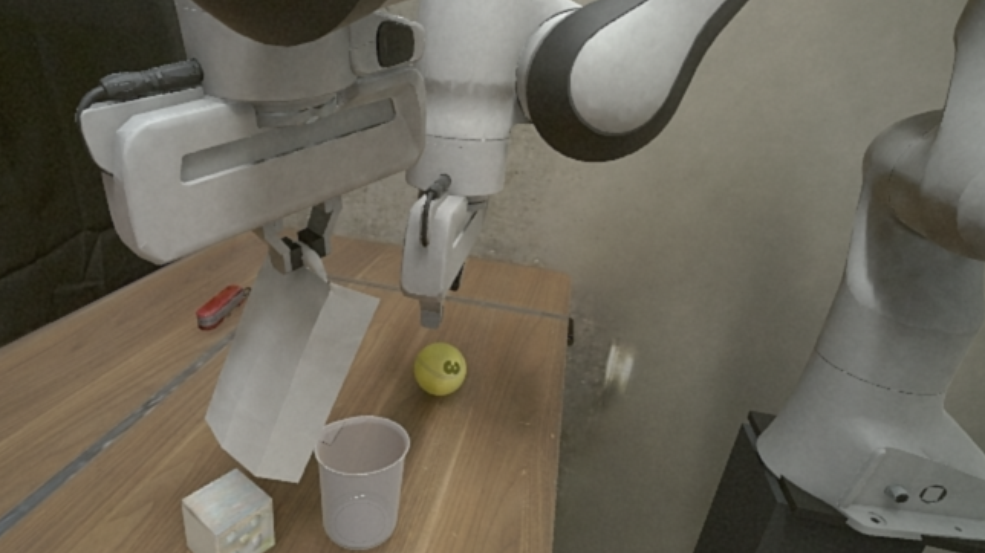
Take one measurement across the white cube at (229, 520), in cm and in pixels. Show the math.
Real span ≈ 8.0 cm
Edges: (190, 549), (266, 494)
Span in the image = sqrt((266 - 190)^2 + (549 - 494)^2) = 94 px
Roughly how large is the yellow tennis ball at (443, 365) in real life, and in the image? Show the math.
Real span ≈ 6.4 cm
Edges: (422, 387), (458, 350)
Span in the image = sqrt((458 - 422)^2 + (387 - 350)^2) = 52 px
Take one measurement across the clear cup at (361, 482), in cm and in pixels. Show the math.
Real span ≈ 7.0 cm
Edges: (319, 476), (400, 488)
Span in the image = sqrt((400 - 319)^2 + (488 - 476)^2) = 82 px
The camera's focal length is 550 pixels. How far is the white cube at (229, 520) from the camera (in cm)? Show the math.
Distance from the camera = focal length * real span / span in the image = 550 * 8.0 / 94 = 46.8 cm
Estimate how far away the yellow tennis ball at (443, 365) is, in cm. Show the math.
Distance from the camera = focal length * real span / span in the image = 550 * 6.4 / 52 = 67.7 cm
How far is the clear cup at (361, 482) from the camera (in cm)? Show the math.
Distance from the camera = focal length * real span / span in the image = 550 * 7.0 / 82 = 47.0 cm
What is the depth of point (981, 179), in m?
0.396
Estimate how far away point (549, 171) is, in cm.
107.3
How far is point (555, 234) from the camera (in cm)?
111.2
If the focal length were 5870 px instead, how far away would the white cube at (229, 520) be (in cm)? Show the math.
Distance from the camera = focal length * real span / span in the image = 5870 * 8.0 / 94 = 499.6 cm
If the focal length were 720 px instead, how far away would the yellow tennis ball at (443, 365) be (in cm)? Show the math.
Distance from the camera = focal length * real span / span in the image = 720 * 6.4 / 52 = 88.6 cm
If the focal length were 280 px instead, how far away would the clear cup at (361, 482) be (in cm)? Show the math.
Distance from the camera = focal length * real span / span in the image = 280 * 7.0 / 82 = 23.9 cm
